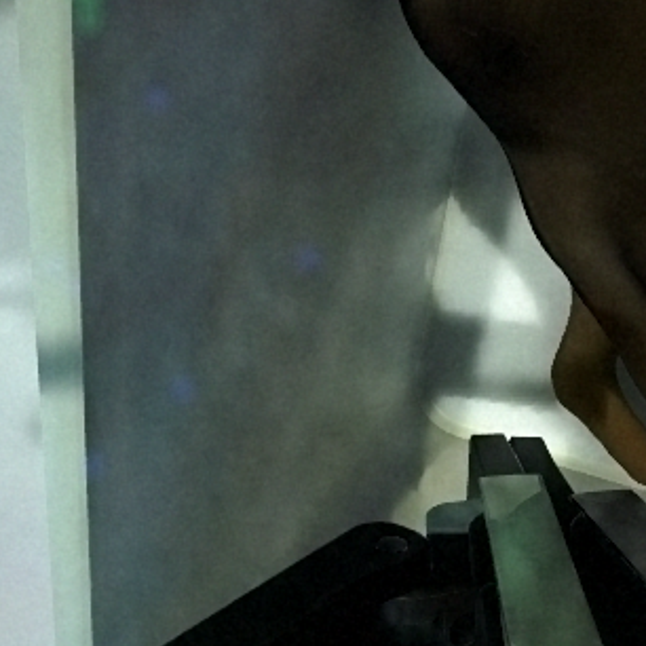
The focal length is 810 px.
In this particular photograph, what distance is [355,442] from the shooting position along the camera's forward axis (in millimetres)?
228

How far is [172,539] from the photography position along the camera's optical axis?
0.475ft

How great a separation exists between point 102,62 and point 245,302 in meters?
0.056

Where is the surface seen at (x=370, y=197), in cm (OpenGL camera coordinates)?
(1.1, 2.8, -18.4)

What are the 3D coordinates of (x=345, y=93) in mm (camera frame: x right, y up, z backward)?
(4, 43, -157)

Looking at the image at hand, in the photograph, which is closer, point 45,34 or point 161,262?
point 45,34

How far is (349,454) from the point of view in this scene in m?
0.226

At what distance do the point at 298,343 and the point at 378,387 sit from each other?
6.7 centimetres

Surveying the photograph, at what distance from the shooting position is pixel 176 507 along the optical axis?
14.3 centimetres

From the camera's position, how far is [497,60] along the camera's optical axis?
5.47 inches

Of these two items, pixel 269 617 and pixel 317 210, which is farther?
pixel 317 210

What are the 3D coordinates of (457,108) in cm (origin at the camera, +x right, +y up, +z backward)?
(3.7, 5.8, -22.3)

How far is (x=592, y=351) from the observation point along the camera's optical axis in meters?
0.224

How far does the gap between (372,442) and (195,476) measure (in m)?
0.104

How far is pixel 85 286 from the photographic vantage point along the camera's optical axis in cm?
10.4

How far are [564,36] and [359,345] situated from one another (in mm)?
95

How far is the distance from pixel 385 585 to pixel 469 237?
0.514 feet

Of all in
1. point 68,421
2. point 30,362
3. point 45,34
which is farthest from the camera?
point 30,362

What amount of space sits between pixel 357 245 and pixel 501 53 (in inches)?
2.36

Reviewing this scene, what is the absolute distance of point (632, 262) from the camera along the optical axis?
15.1 centimetres

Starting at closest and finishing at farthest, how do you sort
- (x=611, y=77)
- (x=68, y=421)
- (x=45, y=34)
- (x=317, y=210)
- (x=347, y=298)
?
(x=45, y=34)
(x=68, y=421)
(x=611, y=77)
(x=317, y=210)
(x=347, y=298)

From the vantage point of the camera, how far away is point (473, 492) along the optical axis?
6.20 inches

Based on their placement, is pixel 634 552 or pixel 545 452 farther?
pixel 545 452
